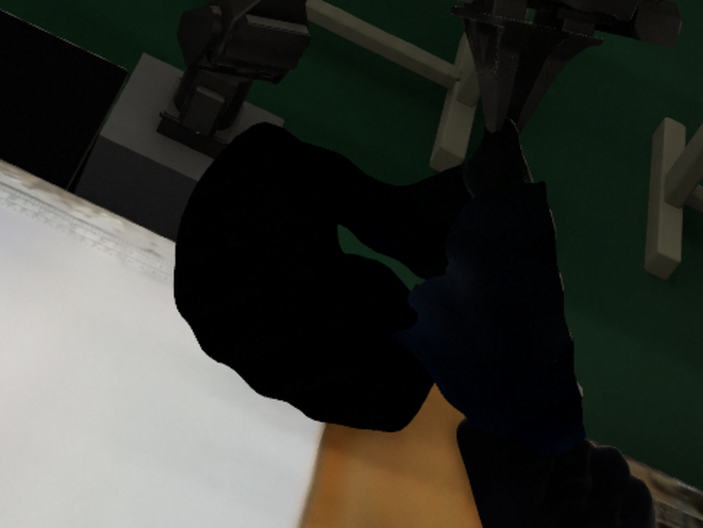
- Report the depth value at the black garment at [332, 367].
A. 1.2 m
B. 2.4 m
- A. 1.2 m
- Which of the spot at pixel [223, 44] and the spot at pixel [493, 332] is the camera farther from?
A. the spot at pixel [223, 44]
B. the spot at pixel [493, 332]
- A. the spot at pixel [223, 44]
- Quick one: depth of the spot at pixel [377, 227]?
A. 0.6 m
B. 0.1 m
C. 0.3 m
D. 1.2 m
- D. 1.2 m
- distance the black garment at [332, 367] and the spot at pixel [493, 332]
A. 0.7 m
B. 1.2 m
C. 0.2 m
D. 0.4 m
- C. 0.2 m
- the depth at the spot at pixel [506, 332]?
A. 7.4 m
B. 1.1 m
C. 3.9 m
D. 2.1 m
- B. 1.1 m
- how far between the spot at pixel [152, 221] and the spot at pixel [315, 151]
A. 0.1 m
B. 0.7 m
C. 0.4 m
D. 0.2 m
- C. 0.4 m
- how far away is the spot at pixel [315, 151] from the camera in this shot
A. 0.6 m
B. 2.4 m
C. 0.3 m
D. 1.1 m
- D. 1.1 m
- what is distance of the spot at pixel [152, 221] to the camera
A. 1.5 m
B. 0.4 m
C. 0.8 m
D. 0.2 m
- A. 1.5 m
